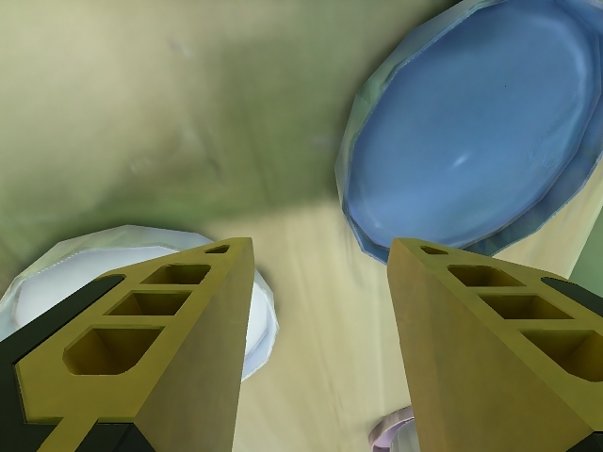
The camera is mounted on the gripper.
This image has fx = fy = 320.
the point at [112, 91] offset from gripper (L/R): 8 cm left
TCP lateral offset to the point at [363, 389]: 5 cm right
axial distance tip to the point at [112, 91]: 6 cm
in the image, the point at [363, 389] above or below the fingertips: below
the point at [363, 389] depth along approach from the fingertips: 7 cm
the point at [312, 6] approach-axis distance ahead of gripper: 7 cm
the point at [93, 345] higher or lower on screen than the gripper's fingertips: lower
